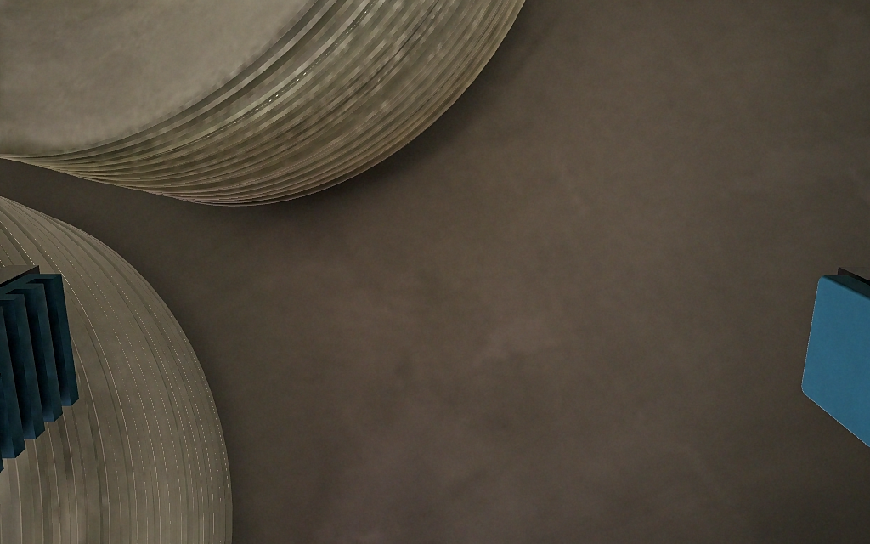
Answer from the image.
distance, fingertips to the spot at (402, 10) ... 129 mm.
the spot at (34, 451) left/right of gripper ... Left.
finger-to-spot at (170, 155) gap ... 143 mm.
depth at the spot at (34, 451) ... 184 mm.
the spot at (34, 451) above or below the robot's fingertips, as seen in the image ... Below.
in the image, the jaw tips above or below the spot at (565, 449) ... Above.
